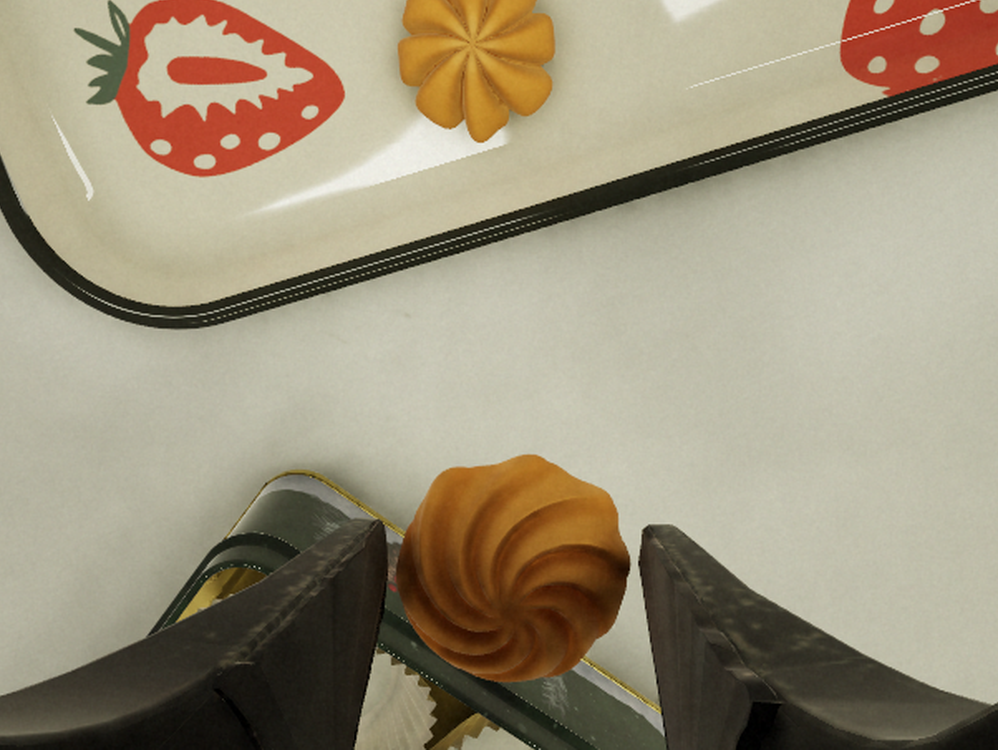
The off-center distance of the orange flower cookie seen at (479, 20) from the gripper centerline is 10 mm to the left.
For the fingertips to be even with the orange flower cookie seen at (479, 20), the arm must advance 123 mm.
